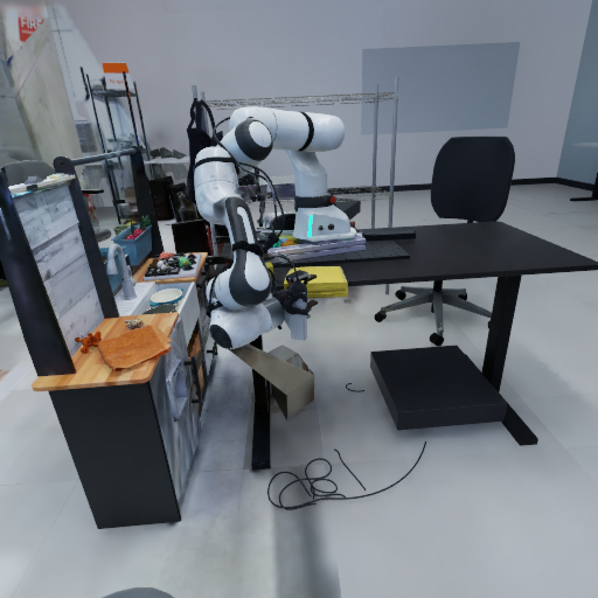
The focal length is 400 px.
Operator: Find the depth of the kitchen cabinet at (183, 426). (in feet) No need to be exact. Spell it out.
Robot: Four feet.
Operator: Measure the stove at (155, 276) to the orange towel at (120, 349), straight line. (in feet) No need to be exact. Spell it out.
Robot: Two feet.
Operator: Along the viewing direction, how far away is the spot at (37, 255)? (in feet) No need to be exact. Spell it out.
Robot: Three feet.
